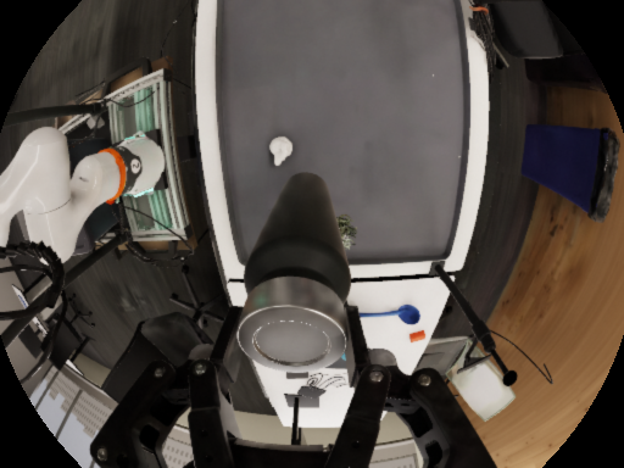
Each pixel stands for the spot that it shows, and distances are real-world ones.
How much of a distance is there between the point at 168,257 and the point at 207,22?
0.71 meters

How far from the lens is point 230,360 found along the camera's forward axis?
0.289 feet

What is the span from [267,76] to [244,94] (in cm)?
6.7

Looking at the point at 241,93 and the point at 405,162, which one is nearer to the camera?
the point at 241,93

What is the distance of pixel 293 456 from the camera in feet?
0.15

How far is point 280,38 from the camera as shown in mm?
371

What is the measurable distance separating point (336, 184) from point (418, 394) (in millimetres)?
493

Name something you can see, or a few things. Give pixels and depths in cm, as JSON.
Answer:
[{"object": "potted plant", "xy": [346, 228], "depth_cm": 45.7}]

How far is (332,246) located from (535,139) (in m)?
1.89

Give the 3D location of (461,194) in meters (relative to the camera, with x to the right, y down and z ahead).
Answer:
(0.398, -0.106, 0.505)

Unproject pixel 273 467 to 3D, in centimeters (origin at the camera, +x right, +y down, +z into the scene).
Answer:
(-1.2, 7.1, 4.1)

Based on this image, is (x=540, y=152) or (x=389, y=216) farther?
(x=540, y=152)

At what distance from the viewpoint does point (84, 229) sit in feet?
1.29

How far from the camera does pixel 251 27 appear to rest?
1.164ft

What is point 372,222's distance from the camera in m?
0.56

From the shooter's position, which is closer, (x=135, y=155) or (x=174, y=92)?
(x=135, y=155)

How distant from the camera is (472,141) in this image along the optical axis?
0.46 m

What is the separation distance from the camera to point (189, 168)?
1.25 meters
